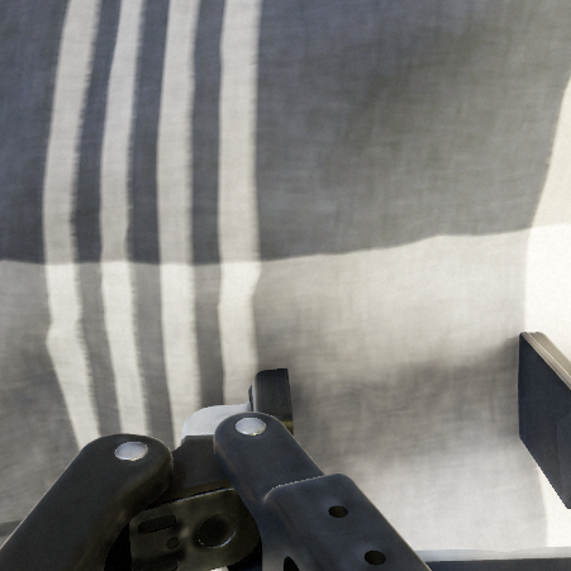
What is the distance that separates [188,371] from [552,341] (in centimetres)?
8.0

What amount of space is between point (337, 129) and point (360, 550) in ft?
0.245

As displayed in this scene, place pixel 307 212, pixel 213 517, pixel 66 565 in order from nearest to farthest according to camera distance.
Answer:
pixel 66 565
pixel 213 517
pixel 307 212

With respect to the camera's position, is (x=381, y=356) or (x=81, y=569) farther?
(x=381, y=356)

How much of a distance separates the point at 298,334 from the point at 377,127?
1.65 inches

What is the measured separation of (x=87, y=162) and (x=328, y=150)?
0.044 m

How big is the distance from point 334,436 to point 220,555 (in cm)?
4.4

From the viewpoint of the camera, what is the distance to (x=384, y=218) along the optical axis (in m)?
0.139

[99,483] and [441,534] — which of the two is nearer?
[99,483]

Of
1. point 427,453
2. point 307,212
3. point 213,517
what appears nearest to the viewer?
point 213,517

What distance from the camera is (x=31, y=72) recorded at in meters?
0.138

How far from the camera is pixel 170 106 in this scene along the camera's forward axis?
5.12 inches

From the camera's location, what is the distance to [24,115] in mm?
137

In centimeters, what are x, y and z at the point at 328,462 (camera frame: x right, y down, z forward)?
(0.9, 3.7, 15.5)

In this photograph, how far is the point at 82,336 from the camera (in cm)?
13.9

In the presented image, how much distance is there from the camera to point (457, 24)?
0.127 metres

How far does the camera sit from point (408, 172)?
0.138 meters

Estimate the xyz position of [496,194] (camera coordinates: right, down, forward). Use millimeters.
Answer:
(43, -18, 147)

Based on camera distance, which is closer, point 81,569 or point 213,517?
point 81,569

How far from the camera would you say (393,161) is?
5.34 inches

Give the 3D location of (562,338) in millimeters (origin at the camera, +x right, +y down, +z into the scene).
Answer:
(61, 12, 161)

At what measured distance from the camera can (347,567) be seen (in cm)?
8.1
